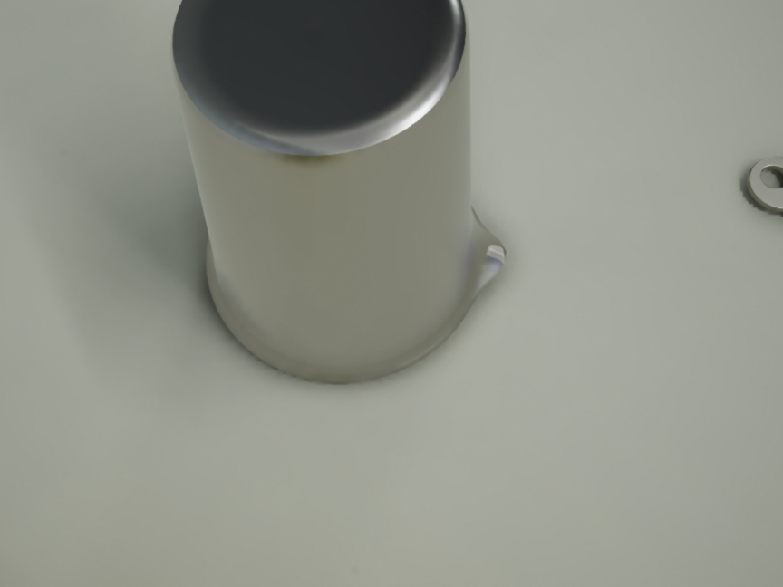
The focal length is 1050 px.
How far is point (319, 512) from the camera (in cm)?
20.6
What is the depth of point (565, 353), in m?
0.217
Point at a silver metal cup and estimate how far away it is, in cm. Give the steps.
Position in the image: (372, 235)
Edge pixels: (194, 173), (471, 126)
Size in pixels = √((471 − 194)² + (173 − 126)²) = 281 px
True size ≈ 4.6 cm
Depth = focal length × true size / size in pixels = 1050 × 4.6 / 281 = 17.2 cm
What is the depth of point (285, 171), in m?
0.153
